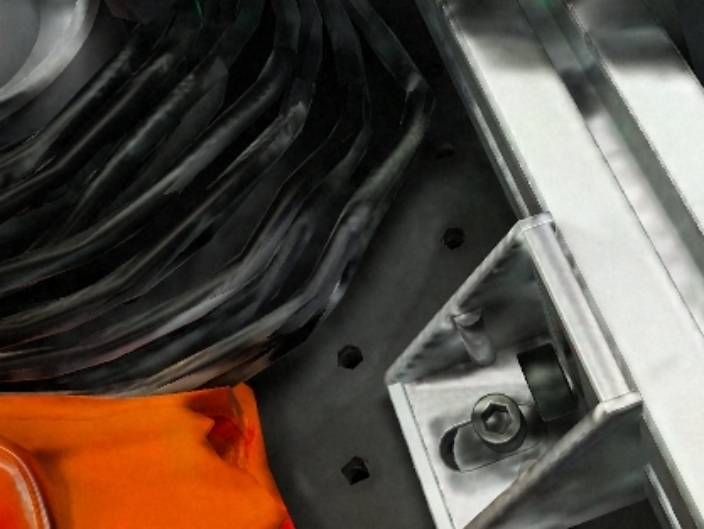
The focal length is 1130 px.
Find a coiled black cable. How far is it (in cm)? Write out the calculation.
Pixel: (81, 229)
Opposite edges: (69, 100), (253, 375)
Span in pixels = √((253 - 69)² + (375 - 100)²) = 331 px
Real span ≈ 6.6 cm
Depth = focal length × real span / span in pixels = 1130 × 6.6 / 331 = 22.5 cm
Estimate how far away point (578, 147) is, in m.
0.213
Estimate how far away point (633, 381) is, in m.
0.184
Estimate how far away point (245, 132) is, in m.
0.282
